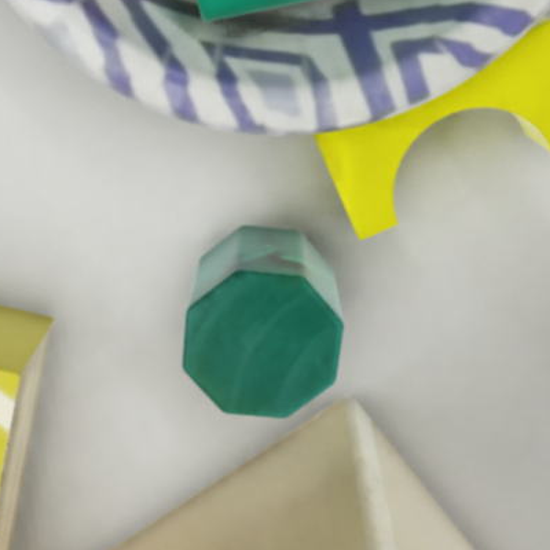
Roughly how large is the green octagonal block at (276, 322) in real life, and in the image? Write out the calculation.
True size: about 3.8 cm
Edges: (185, 314), (343, 329)
Size in the image = sqrt((343 - 185)^2 + (329 - 314)^2) = 159 px
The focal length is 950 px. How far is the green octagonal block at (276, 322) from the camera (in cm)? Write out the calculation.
Depth = focal length * true size / size in the image = 950 * 3.8 / 159 = 22.7 cm
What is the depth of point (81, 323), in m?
0.272
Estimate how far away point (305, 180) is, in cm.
25.6
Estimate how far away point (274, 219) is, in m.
0.260
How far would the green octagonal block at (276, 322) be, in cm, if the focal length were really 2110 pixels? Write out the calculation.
Depth = focal length * true size / size in the image = 2110 * 3.8 / 159 = 50.4 cm
